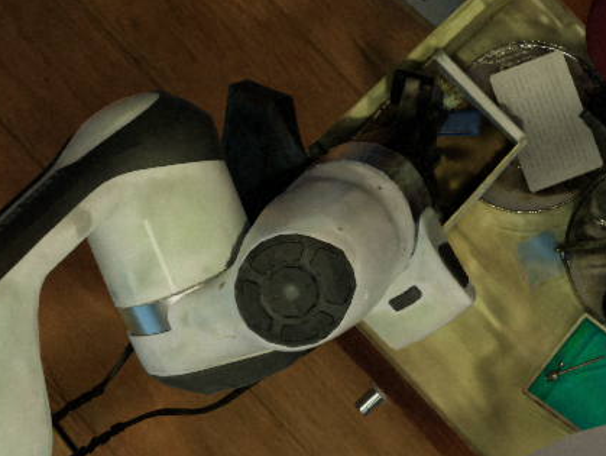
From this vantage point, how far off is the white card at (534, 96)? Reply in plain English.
Looking through the camera, the white card at (534, 96) is about 2.41 metres away.
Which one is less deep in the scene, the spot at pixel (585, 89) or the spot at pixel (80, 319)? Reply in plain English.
Comparing the spot at pixel (585, 89) and the spot at pixel (80, 319), the smaller distance from the camera belongs to the spot at pixel (585, 89).
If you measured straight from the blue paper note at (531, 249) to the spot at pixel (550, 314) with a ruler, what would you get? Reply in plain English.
Straight-line distance, the blue paper note at (531, 249) to the spot at pixel (550, 314): 0.05 metres.
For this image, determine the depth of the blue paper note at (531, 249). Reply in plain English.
The blue paper note at (531, 249) is at a depth of 2.40 metres.
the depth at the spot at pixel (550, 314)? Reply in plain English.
Seen from the camera, the spot at pixel (550, 314) lies at a depth of 2.40 metres.
